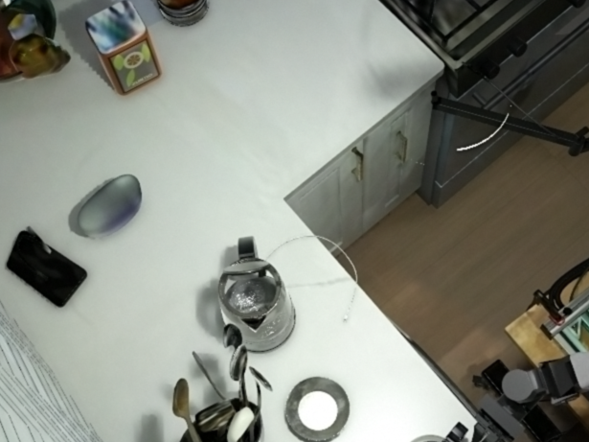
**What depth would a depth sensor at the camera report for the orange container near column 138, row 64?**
Close to 2.50 m.

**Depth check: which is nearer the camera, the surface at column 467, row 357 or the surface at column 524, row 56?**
The surface at column 524, row 56.

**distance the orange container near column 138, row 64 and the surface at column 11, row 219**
About 0.46 m apart.

